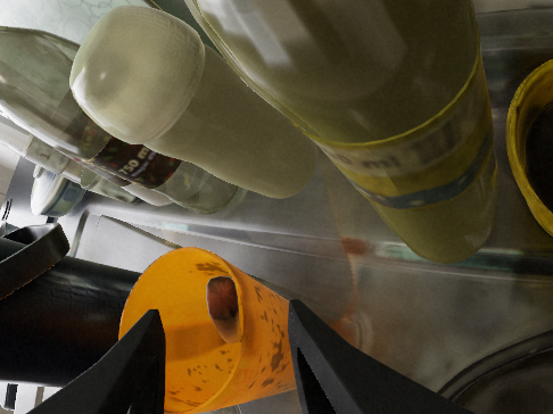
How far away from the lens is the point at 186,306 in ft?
0.655

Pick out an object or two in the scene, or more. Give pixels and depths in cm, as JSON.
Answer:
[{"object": "dish soap bottle", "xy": [304, 9], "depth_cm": 4.4}]

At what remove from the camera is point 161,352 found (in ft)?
0.306

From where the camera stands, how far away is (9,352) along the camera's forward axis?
0.145 m

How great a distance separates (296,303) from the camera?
0.098 metres

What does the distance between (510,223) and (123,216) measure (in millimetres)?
409

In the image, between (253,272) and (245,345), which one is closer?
(245,345)

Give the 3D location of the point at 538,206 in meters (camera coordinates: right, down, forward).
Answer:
(0.117, 0.001, 0.123)

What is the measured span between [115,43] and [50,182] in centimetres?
40.7

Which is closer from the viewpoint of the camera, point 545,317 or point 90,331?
point 545,317

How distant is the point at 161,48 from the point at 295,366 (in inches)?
5.48

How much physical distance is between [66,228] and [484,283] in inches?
22.54

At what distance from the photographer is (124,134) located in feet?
0.520

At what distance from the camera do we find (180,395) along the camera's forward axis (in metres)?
0.158

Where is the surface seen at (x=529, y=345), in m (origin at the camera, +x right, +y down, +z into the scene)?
(0.151, 0.081, 0.156)

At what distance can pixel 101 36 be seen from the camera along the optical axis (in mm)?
130

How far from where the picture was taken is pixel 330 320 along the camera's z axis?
0.228 metres

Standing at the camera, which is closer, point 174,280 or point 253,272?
point 174,280
